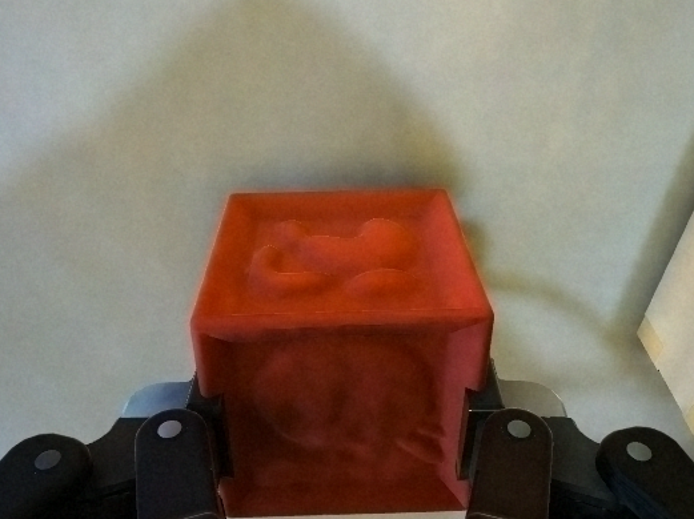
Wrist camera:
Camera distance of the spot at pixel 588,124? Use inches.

6.5 inches

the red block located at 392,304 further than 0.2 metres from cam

no

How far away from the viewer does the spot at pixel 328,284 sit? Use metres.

0.126 metres

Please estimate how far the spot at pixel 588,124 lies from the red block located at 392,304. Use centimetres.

8.3 centimetres

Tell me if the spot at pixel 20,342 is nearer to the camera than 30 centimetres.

yes

